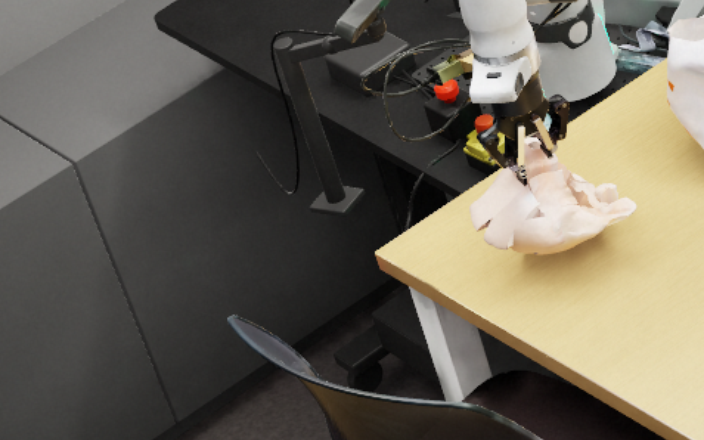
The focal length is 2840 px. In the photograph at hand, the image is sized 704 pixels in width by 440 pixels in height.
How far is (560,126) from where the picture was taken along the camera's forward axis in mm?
3956

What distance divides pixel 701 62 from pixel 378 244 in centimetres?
176.0

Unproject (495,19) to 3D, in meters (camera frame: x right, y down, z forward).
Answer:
(0.191, -0.267, 3.795)

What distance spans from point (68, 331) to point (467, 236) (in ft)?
4.626

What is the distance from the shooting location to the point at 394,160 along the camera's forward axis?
4656 millimetres

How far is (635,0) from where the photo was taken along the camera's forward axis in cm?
469.2

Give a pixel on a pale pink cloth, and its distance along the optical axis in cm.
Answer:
[542, 210], 394.1 cm

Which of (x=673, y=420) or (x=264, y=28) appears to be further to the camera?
(x=264, y=28)

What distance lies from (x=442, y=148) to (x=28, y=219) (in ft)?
3.149

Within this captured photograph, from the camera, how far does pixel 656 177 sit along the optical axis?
4.146 metres

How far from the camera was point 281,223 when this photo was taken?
18.290 ft

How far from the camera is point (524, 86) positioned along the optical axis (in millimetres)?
3864

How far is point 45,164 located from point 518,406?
1.406 m

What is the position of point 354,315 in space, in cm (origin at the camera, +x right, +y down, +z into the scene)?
(0.6, 19.5, 582.0)

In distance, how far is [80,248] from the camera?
5.314 meters

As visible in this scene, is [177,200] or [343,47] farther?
[177,200]

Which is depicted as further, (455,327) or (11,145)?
(11,145)

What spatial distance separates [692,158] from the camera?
4160 millimetres
